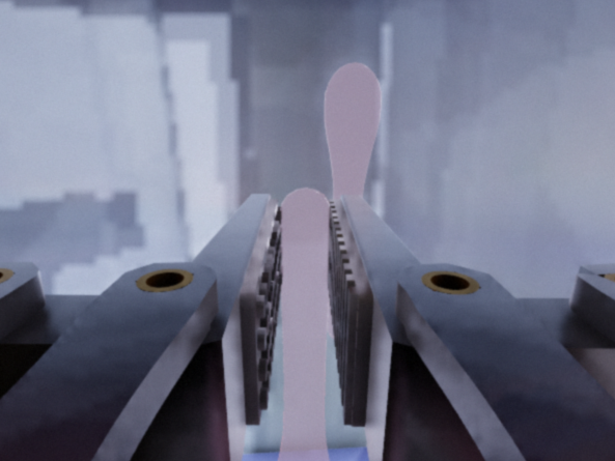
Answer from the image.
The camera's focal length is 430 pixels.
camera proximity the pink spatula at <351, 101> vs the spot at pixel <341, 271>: The spot at pixel <341, 271>
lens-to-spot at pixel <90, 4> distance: 14cm
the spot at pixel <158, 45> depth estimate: 16cm
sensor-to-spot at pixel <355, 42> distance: 16cm
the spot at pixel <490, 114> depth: 16cm
